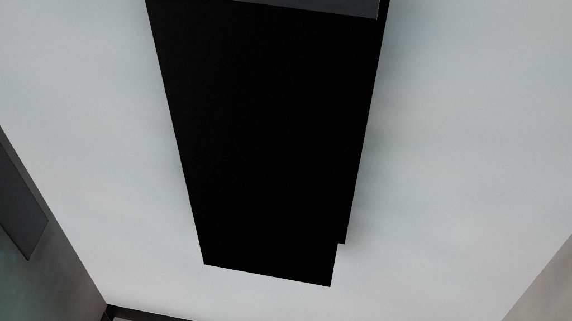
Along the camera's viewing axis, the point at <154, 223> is 1202 mm out.
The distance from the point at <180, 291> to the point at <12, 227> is 489 mm.
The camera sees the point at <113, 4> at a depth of 743 mm.
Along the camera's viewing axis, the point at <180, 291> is 1466 mm out.
